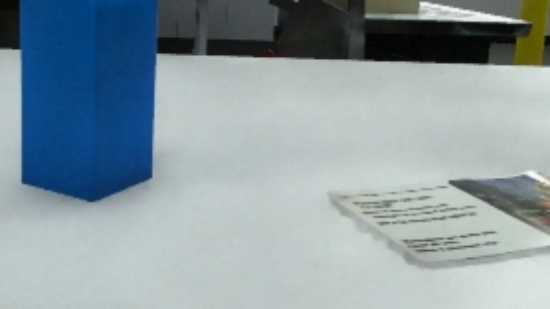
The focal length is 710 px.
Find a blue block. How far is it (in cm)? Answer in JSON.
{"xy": [72, 94], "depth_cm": 20.8}
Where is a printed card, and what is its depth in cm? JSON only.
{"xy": [458, 205], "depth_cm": 21.9}
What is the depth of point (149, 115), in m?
0.228
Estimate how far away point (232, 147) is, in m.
0.278
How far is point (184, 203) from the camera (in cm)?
21.6
